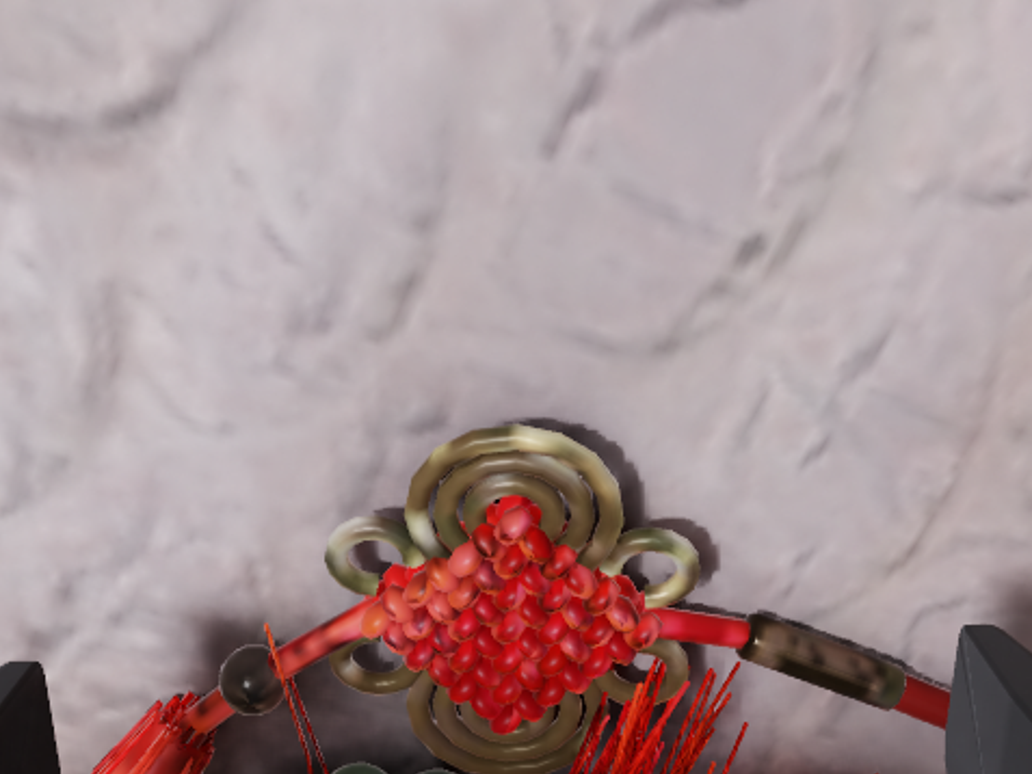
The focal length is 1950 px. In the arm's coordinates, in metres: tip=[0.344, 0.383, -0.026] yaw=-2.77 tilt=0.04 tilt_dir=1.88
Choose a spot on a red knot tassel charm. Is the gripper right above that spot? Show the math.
Red knot tassel charm: at (490, 597)
Spot straight below the gripper: (505, 579)
Offset right in the image ~ -0.001 m
Offset up in the image ~ -0.004 m
Image right, in the arm's axes = (cos(yaw), sin(yaw)) = (cos(-2.77), sin(-2.77)) = (-0.932, -0.363)
Image up, in the arm's axes = (-sin(yaw), cos(yaw)) = (0.363, -0.932)
Move = offset right * image right + offset up * image up = -0.001 * (-0.932, -0.363) + (-0.004) * (0.363, -0.932) = (-0.001, 0.004) m
Goal = tip + move = (0.344, 0.383) + (-0.001, 0.004) = (0.343, 0.387) m
Distance to move = sqrt((-0.001)**2 + 0.004**2) = 0.004 m
Lined up (within 0.02 m)? 0.004 < 0.02, so yes
